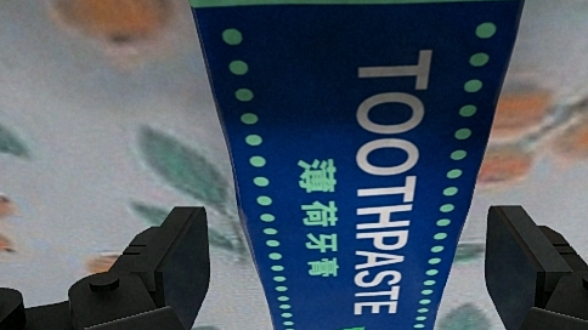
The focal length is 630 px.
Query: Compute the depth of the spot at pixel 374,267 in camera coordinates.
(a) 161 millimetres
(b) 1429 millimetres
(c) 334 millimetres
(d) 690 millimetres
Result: (a)
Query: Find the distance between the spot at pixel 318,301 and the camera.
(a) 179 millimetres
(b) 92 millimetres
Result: (a)
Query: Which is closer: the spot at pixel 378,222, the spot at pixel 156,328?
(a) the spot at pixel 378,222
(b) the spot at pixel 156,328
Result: (b)
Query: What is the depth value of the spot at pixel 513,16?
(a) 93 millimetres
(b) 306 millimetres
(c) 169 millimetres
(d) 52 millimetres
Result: (a)
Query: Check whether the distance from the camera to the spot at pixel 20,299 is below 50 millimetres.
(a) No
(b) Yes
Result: (a)
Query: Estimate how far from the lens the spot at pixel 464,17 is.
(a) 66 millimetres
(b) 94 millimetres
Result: (b)
